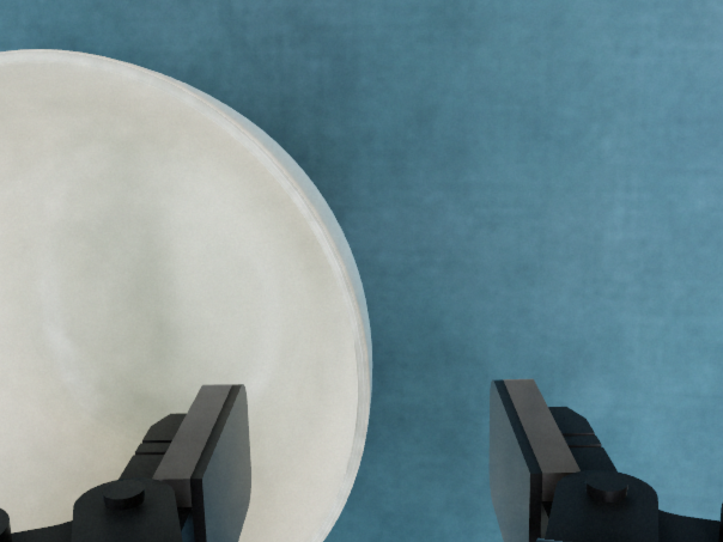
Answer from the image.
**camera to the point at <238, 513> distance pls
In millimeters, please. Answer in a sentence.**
Relative to the camera, the point at <238, 513> sits at a depth of 146 millimeters.

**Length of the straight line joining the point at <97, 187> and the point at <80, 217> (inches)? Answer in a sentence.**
Measured in 3D, the distance from the point at <97, 187> to the point at <80, 217> is 0.4 inches.

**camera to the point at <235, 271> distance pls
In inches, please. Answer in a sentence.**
From the viewpoint of this photo, the point at <235, 271> is 8.7 inches away.

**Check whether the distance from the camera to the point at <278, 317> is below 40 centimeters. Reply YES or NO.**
YES

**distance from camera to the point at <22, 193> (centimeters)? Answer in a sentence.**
The distance between the lens and the point at <22, 193> is 21.7 centimeters.

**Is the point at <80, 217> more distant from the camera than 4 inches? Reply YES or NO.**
YES

